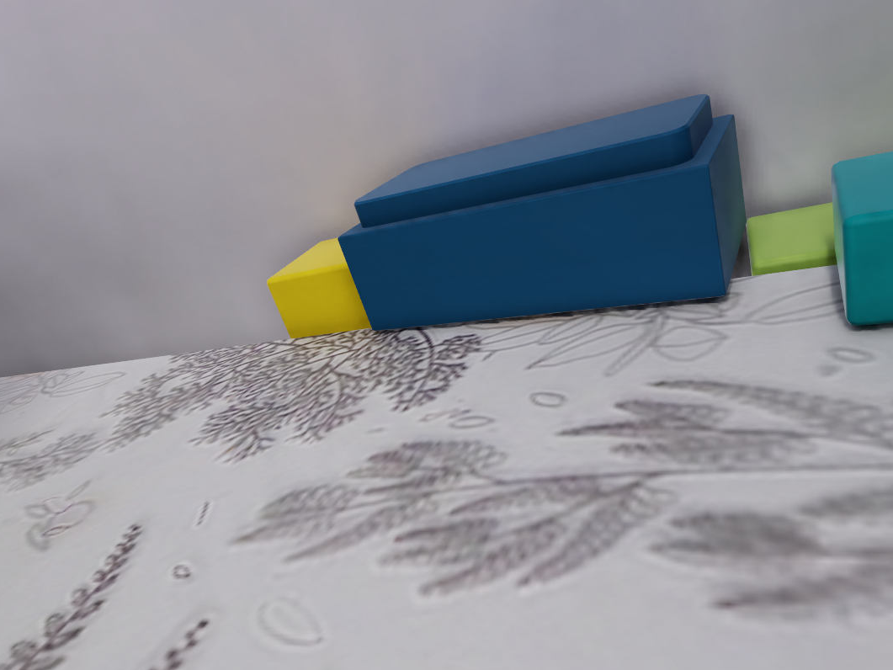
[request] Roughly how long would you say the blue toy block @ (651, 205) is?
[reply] At its longest, the blue toy block @ (651, 205) measures roughly 0.068 m.
